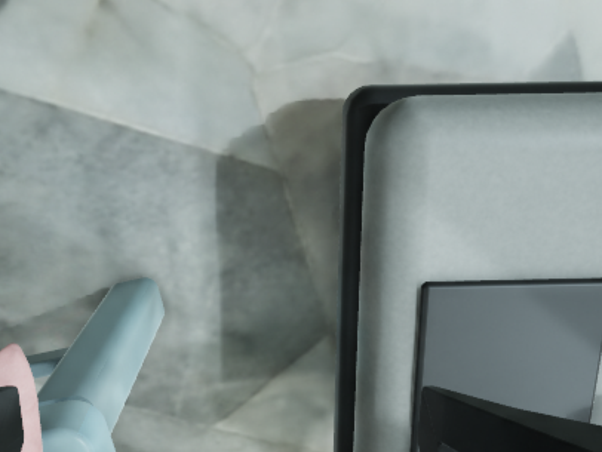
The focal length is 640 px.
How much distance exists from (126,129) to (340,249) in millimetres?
253

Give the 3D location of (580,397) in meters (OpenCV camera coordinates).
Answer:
(0.229, 0.142, 0.534)

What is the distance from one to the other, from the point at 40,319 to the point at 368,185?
41.2 cm

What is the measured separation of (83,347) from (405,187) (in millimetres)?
302

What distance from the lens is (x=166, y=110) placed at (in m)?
0.658

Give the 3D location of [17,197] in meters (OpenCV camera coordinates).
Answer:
(-0.302, -0.030, 0.663)

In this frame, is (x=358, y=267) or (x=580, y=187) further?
(x=358, y=267)

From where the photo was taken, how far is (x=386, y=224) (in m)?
0.505

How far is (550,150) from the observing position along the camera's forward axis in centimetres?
49.0

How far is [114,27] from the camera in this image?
0.635m

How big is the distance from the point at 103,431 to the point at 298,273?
1.030ft

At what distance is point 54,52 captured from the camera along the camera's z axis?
0.634 meters

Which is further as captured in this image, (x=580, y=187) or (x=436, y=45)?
(x=436, y=45)

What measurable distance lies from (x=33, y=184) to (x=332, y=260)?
33.2 centimetres

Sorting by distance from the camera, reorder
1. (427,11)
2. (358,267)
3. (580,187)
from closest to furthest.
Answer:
1. (580,187)
2. (358,267)
3. (427,11)

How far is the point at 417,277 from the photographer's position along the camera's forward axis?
19.88 inches

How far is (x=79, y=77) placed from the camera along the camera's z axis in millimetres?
642

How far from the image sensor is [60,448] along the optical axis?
415 millimetres

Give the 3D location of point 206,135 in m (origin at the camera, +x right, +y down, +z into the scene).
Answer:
(-0.099, -0.093, 0.667)

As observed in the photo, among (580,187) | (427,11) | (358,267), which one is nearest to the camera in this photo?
(580,187)

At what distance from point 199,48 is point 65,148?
0.566 ft

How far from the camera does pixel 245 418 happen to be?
748 mm
